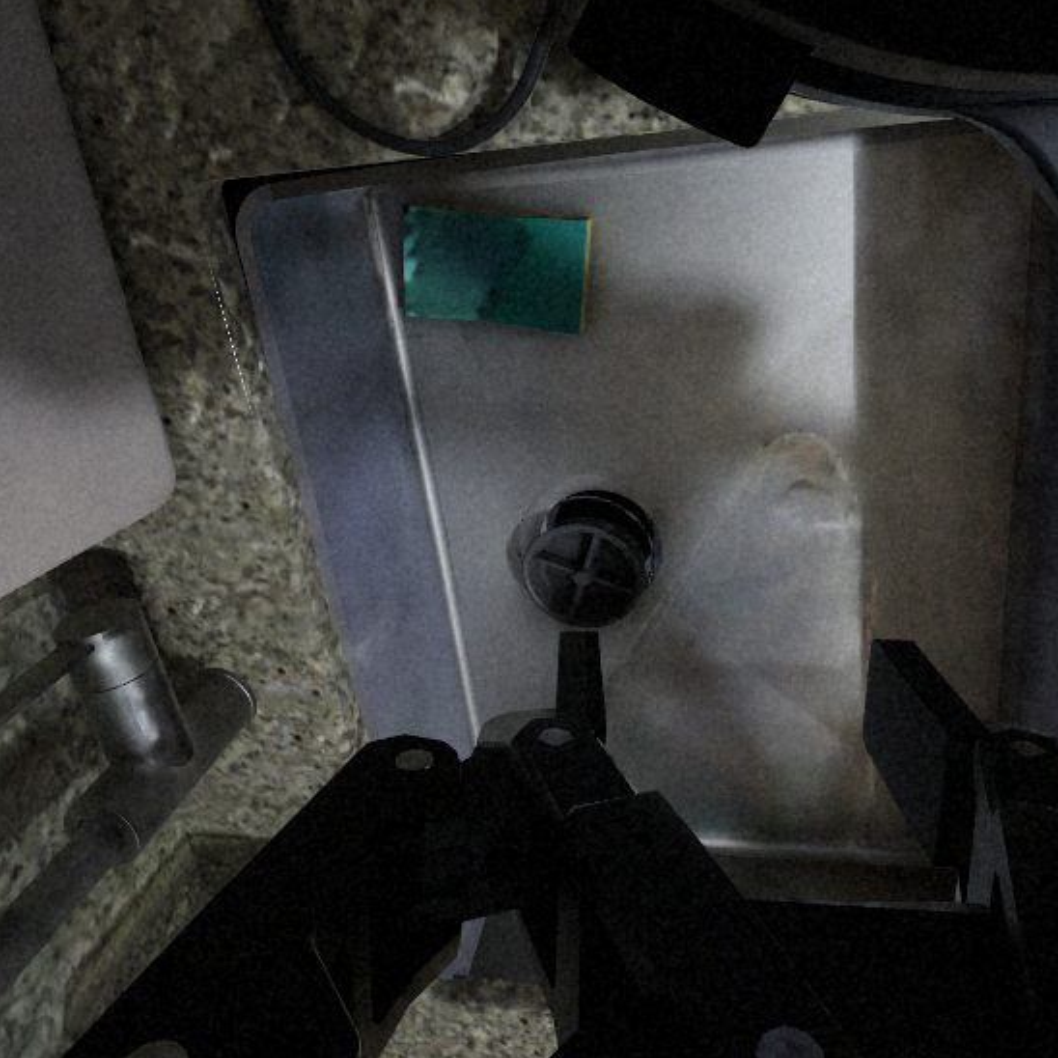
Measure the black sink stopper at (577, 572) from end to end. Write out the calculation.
Real size ≈ 8.5 cm
Edge pixels: (521, 572), (646, 572)
Size in pixels = 646 − 521 = 125 px
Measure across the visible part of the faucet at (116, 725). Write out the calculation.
Real size ≈ 7.8 cm
Edge pixels: (75, 690), (192, 789)
Size in pixels = √((192 − 75)² + (789 − 690)²) = 153 px
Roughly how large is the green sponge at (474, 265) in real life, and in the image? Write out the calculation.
Real size ≈ 11.4 cm
Edge pixels: (403, 259), (588, 275)
Size in pixels = √((588 − 403)² + (275 − 259)²) = 186 px
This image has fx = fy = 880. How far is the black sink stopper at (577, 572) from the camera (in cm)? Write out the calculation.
Depth = focal length × real size ÷ size in pixels = 880 × 8.5 ÷ 125 = 59.8 cm
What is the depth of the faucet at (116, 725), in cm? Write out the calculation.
Depth = focal length × real size ÷ size in pixels = 880 × 7.8 ÷ 153 = 44.9 cm
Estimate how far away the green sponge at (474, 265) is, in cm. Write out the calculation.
Depth = focal length × real size ÷ size in pixels = 880 × 11.4 ÷ 186 = 53.9 cm
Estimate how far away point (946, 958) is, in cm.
8.6
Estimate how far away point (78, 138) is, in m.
0.40
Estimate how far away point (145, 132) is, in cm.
39.4
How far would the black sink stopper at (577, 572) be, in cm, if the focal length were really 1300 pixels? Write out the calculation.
Depth = focal length × real size ÷ size in pixels = 1300 × 8.5 ÷ 125 = 88.4 cm
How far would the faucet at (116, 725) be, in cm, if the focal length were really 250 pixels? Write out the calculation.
Depth = focal length × real size ÷ size in pixels = 250 × 7.8 ÷ 153 = 12.7 cm
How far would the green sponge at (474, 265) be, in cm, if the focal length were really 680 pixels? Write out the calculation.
Depth = focal length × real size ÷ size in pixels = 680 × 11.4 ÷ 186 = 41.7 cm
